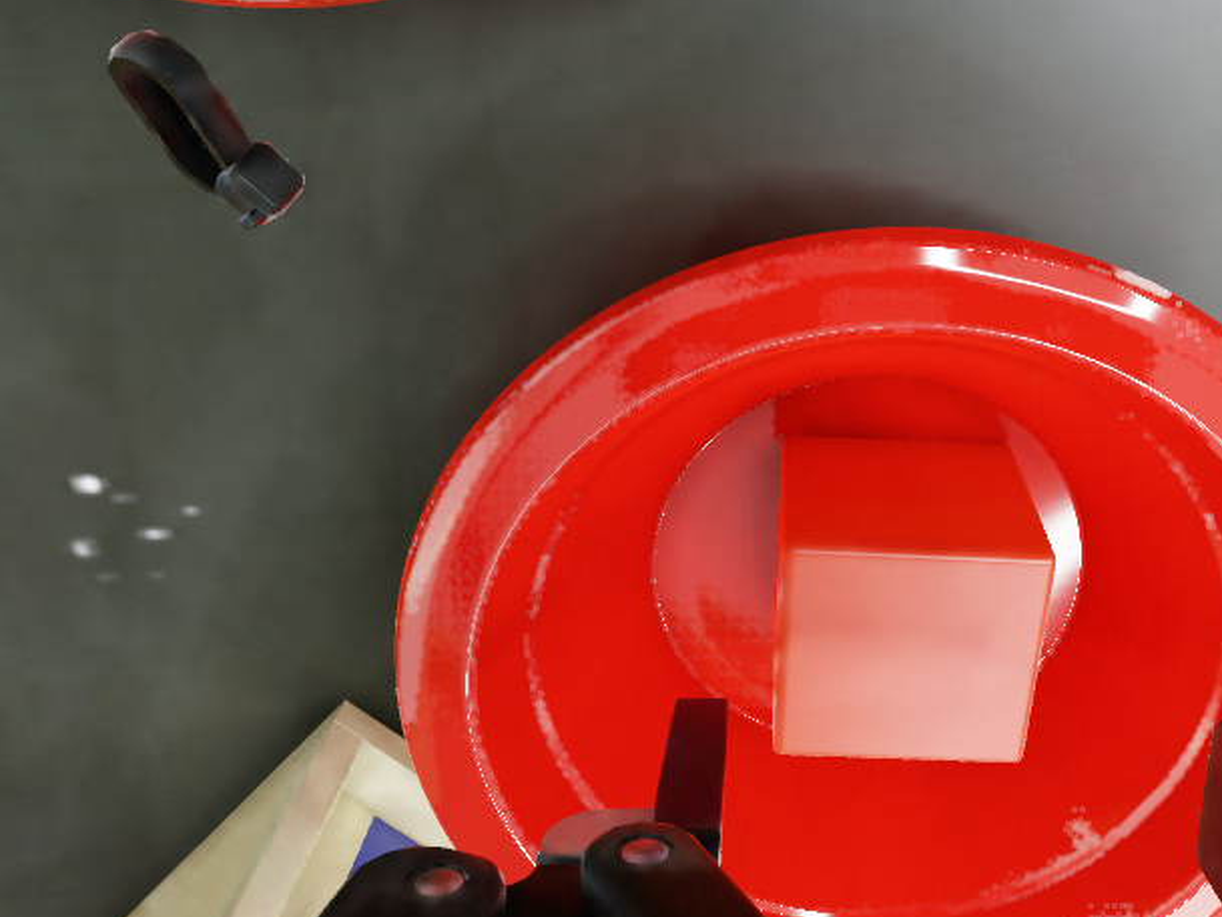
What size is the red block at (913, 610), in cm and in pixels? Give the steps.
Real size ≈ 6.1 cm
Endpoints: (907, 758), (921, 441)
Size in pixels = √((921 - 907)² + (758 - 441)²) = 317 px
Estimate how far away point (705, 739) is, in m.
0.144
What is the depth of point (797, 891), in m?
0.261
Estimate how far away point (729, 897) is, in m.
0.108
